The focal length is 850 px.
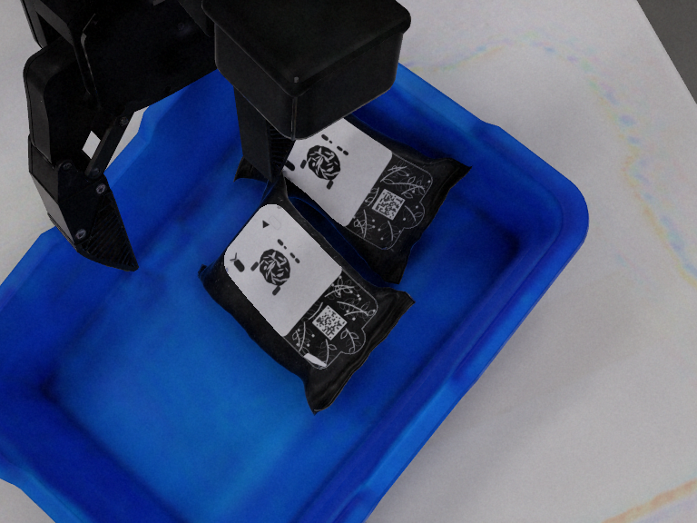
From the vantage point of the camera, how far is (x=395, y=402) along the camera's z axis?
51.9 centimetres

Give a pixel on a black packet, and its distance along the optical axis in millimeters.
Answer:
[283,317], 494 millimeters

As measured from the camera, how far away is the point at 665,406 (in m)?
0.509

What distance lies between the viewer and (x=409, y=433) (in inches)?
17.81

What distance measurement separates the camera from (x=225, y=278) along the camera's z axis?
0.513 m

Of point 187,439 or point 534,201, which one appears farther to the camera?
point 187,439

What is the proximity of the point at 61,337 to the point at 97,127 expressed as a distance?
22.4 cm

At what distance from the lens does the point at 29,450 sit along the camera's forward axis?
480 millimetres

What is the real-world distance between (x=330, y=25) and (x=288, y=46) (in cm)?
1.4

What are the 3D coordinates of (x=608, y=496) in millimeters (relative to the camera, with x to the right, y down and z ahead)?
(152, 137, 504)

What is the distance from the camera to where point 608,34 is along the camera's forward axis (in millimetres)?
549

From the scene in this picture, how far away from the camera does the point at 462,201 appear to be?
0.537 metres

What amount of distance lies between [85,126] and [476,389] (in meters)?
0.285

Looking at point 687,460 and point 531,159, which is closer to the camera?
point 531,159

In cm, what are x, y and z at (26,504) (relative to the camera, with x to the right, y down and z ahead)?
(-20.5, 15.5, 53.7)

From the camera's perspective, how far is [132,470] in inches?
20.88

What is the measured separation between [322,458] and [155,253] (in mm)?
170

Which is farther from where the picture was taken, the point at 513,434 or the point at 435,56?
the point at 435,56
